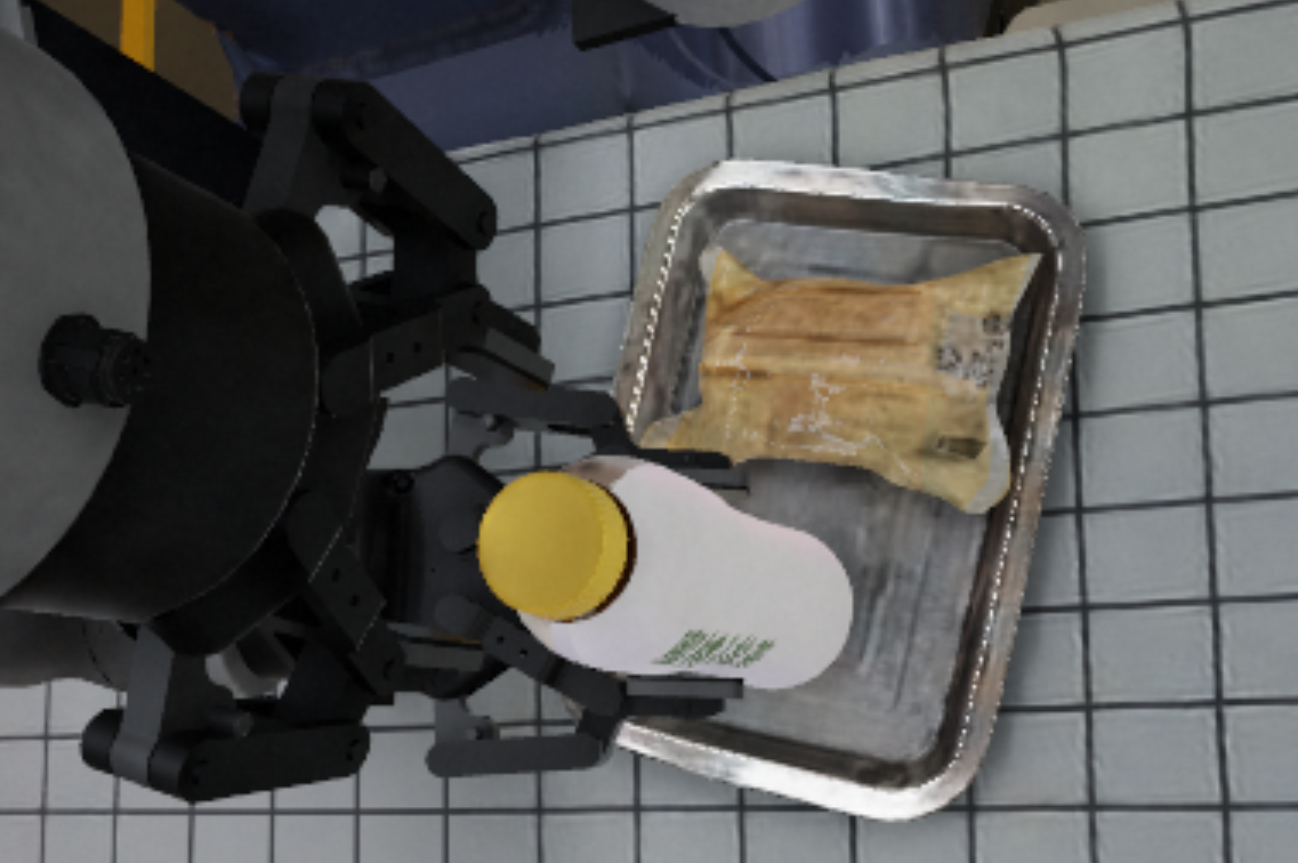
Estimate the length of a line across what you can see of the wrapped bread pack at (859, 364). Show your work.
Physical size ≈ 12.1 cm
Edge pixels: (702, 343), (999, 383)
Size in pixels = sqrt((999 - 702)^2 + (383 - 343)^2) = 300 px
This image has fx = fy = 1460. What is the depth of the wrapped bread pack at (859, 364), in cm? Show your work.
Distance from the camera = focal length * physical size / size in pixels = 1460 * 12.1 / 300 = 58.9 cm
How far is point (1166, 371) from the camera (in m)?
0.56
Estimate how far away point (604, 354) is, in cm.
65.7
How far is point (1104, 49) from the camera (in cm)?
58.5
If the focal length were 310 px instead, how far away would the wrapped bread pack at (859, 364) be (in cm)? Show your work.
Distance from the camera = focal length * physical size / size in pixels = 310 * 12.1 / 300 = 12.5 cm
